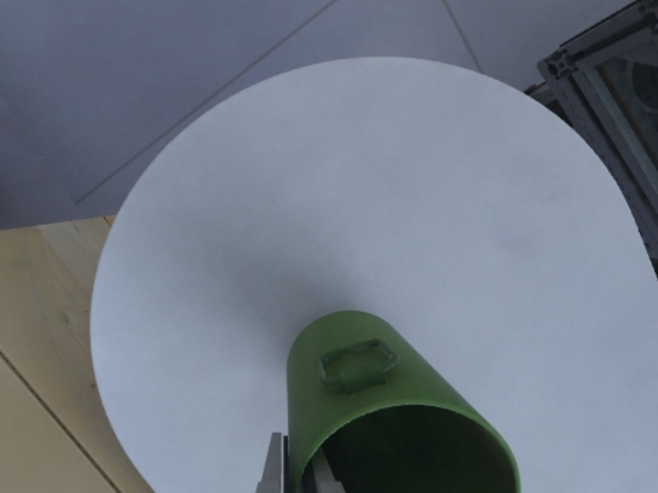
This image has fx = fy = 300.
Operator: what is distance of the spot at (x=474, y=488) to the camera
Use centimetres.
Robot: 12.5 centimetres
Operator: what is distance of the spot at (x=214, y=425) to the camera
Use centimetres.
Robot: 21.1 centimetres
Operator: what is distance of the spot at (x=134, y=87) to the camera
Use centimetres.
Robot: 53.4 centimetres
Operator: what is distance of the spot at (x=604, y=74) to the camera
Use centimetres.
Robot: 37.1 centimetres
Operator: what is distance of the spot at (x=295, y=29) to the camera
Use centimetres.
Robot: 56.8 centimetres
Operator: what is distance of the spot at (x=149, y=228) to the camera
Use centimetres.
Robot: 18.6 centimetres
